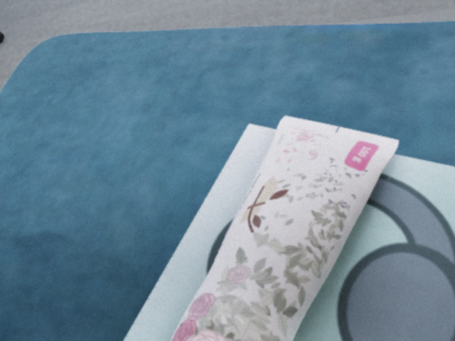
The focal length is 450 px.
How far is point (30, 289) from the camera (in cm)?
32.5
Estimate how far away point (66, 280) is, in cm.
32.1
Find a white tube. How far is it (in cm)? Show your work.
Pixel: (276, 264)
Opposite edges: (235, 215), (333, 264)
Size in pixels = √((333 - 235)² + (264 - 215)²) = 110 px
Real size ≈ 4.2 cm
Depth = focal length · real size / size in pixels = 450 · 4.2 / 110 = 17.2 cm
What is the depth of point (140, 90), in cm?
42.6
